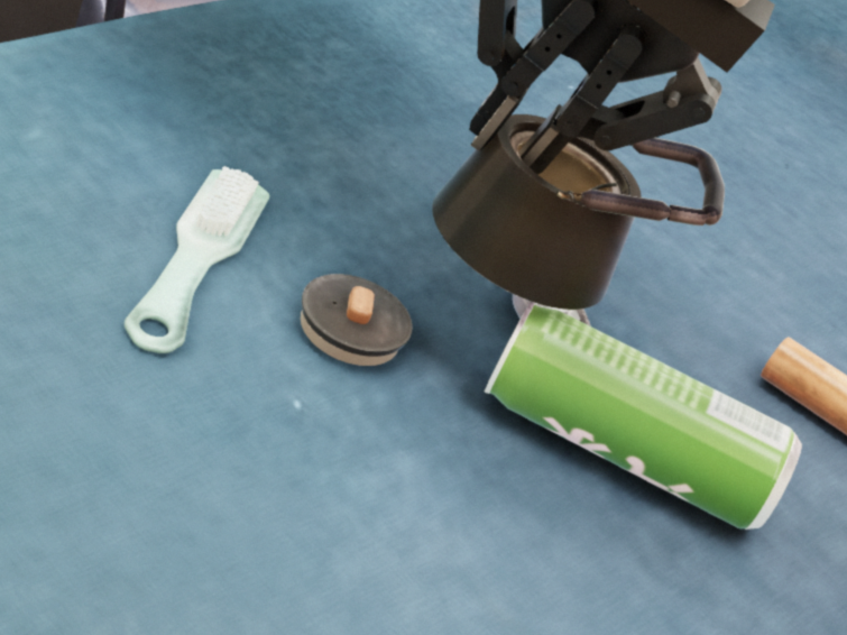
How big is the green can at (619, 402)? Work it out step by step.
Physical size ≈ 14.6 cm
Endpoints: (507, 344), (785, 488)
Size in the image = √((785 - 507)² + (488 - 344)²) = 313 px
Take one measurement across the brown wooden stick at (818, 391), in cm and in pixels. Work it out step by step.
Physical size ≈ 2.6 cm
Endpoints: (807, 408), (834, 367)
Size in the image = √((834 - 807)² + (408 - 367)²) = 49 px
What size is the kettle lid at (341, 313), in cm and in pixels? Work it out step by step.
Physical size ≈ 5.6 cm
Endpoints: (303, 294), (403, 345)
Size in the image = √((403 - 303)² + (345 - 294)²) = 112 px
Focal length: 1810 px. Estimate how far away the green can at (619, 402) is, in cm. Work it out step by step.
Distance from the camera = focal length × physical size / size in the image = 1810 × 14.6 / 313 = 84.4 cm
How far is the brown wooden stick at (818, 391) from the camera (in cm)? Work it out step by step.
Distance from the camera = focal length × physical size / size in the image = 1810 × 2.6 / 49 = 96.0 cm
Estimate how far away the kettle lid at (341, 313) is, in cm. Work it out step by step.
Distance from the camera = focal length × physical size / size in the image = 1810 × 5.6 / 112 = 90.5 cm
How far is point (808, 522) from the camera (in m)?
0.906
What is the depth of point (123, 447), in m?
0.804
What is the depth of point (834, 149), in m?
1.237
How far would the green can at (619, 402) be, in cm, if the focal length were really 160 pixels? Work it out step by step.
Distance from the camera = focal length × physical size / size in the image = 160 × 14.6 / 313 = 7.5 cm
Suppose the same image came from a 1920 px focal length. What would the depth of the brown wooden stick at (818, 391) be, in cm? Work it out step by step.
Distance from the camera = focal length × physical size / size in the image = 1920 × 2.6 / 49 = 101.9 cm
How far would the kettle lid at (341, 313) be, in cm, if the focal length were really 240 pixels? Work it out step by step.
Distance from the camera = focal length × physical size / size in the image = 240 × 5.6 / 112 = 12.0 cm
